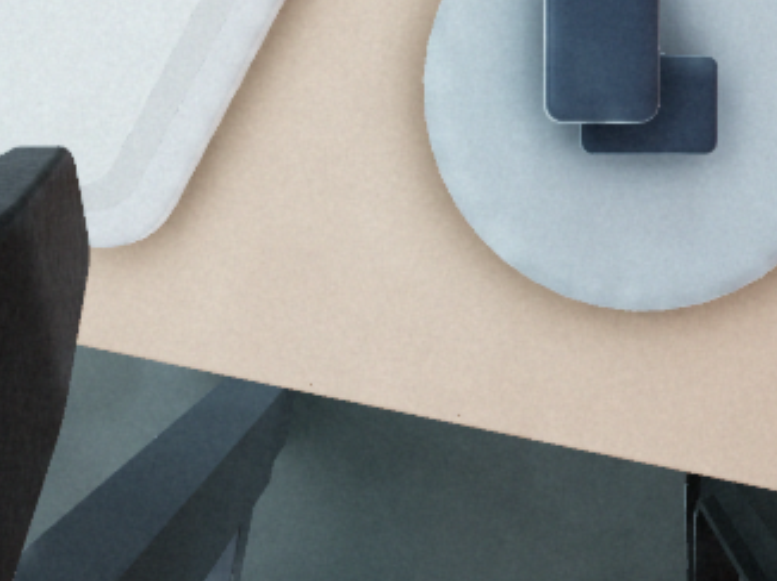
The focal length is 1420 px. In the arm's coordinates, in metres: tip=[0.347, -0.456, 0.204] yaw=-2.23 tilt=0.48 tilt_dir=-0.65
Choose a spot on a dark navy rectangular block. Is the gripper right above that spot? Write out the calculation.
Dark navy rectangular block: pixel (599, 65)
Going straight down, the gripper lands at: (537, 188)
Offset right in the picture: about 0.010 m
Offset up in the picture: about 0.019 m
Picture right, in the arm's axes = (cos(yaw), sin(yaw)) = (cos(-2.23), sin(-2.23)) = (-0.612, -0.790)
Picture up, in the arm's axes = (-sin(yaw), cos(yaw)) = (0.790, -0.612)
Move = offset right * picture right + offset up * picture up = 0.010 * (-0.612, -0.790) + 0.019 * (0.790, -0.612) = (0.009, -0.020) m
New position = tip + move = (0.347, -0.456) + (0.009, -0.020) = (0.356, -0.476) m
Length of the move = sqrt(0.009^2 + (-0.020)^2) = 0.022 m
Lined up (within 0.02 m)? 0.022 >= 0.02, so no
